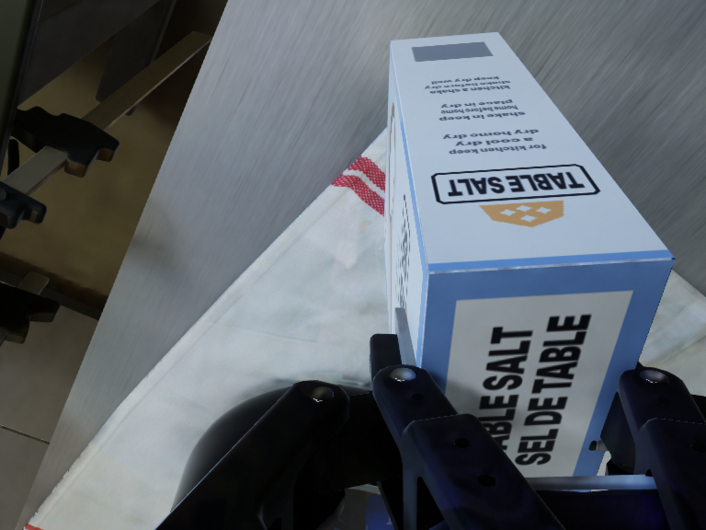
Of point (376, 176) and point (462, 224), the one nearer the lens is point (462, 224).
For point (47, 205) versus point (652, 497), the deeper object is point (47, 205).
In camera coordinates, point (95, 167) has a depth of 52.6 inches.
